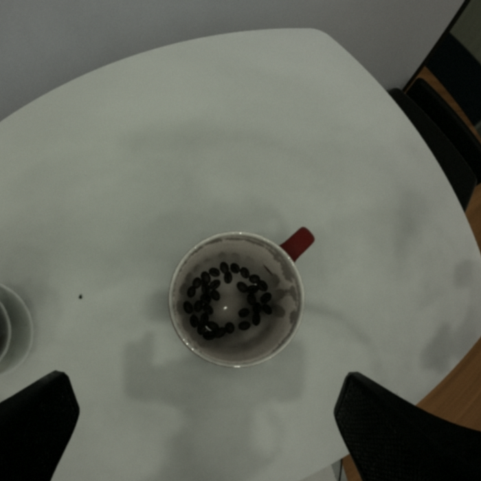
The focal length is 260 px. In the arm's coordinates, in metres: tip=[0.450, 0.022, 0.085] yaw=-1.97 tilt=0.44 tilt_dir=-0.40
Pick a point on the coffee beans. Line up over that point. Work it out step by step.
Coffee beans: at (190, 291)
Going straight down, the gripper lands at: (208, 361)
Gap right in the image ≈ -0.015 m
Gap up in the image ≈ 0.051 m
Image right, in the arm's axes = (cos(yaw), sin(yaw)) = (cos(-1.97), sin(-1.97)) = (-0.389, -0.921)
Image up, in the arm's axes = (-sin(yaw), cos(yaw)) = (0.921, -0.389)
Move = gap right × image right + gap up × image up = -0.015 × (-0.389, -0.921) + 0.051 × (0.921, -0.389) = (0.053, -0.006) m
New position = tip + move = (0.450, 0.022) + (0.053, -0.006) = (0.503, 0.016) m
Length of the move = √(0.053² + (-0.006)²) = 0.053 m
Already lined up (within 0.02 m)? 0.053 ≥ 0.02, so no
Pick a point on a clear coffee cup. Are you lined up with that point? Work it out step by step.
Clear coffee cup: at (0, 318)
Going straight down, the gripper lands at: (208, 361)
Gap right in the image ≈ -0.175 m
Gap up in the image ≈ 0.018 m
Image right, in the arm's axes = (cos(yaw), sin(yaw)) = (cos(-1.97), sin(-1.97)) = (-0.389, -0.921)
Image up, in the arm's axes = (-sin(yaw), cos(yaw)) = (0.921, -0.389)
Move = gap right × image right + gap up × image up = -0.175 × (-0.389, -0.921) + 0.018 × (0.921, -0.389) = (0.085, 0.154) m
New position = tip + move = (0.450, 0.022) + (0.085, 0.154) = (0.535, 0.176) m
Length of the move = √(0.085² + 0.154²) = 0.176 m
Lined up (within 0.02 m)? 0.176 ≥ 0.02, so no
